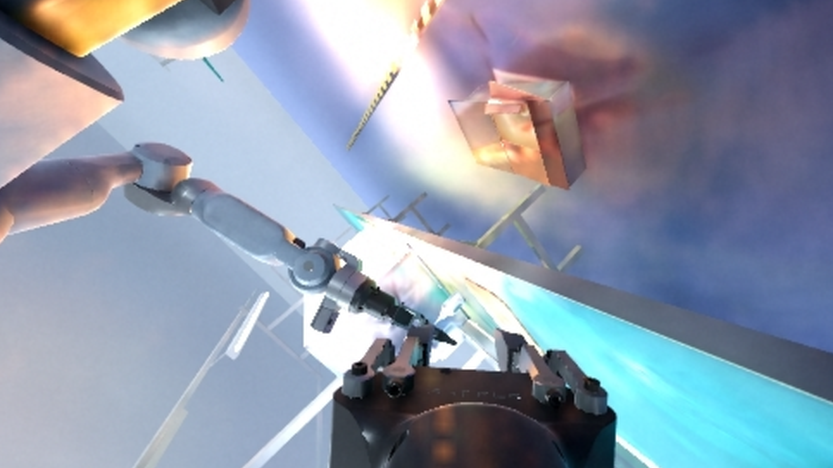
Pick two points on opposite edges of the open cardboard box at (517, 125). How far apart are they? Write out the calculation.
True span ~ 39.3 cm
Opposite edges: (517, 83), (517, 173)
Apparent span = 173 - 83 = 90 px
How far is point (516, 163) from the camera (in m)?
1.486
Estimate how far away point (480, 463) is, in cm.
6.3
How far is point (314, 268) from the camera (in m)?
0.600
